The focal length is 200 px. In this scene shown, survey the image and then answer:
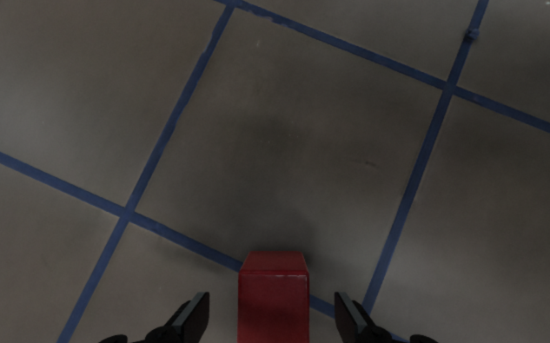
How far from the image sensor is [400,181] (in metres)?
0.189

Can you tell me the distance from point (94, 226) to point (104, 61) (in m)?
0.166

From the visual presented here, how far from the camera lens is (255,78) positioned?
0.670ft

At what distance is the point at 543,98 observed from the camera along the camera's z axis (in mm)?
192

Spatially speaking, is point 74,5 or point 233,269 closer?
point 233,269

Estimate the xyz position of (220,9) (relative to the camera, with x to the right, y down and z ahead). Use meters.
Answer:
(-0.057, -0.170, 0.214)

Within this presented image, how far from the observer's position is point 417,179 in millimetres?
188

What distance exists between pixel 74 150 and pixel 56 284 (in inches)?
4.97

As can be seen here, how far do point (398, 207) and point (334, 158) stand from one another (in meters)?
0.075

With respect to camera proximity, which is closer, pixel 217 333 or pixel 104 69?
pixel 217 333

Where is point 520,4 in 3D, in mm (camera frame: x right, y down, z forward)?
(253, -172, 203)

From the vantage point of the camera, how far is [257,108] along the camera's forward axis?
0.659ft

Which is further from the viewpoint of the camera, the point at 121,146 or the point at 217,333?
the point at 121,146

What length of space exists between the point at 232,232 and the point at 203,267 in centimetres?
4.1

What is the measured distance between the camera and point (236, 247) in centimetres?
18.7

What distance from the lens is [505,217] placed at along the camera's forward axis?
182mm

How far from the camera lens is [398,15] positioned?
20.6 cm

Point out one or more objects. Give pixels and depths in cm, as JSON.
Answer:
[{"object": "red block", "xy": [262, 308], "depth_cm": 13.4}]
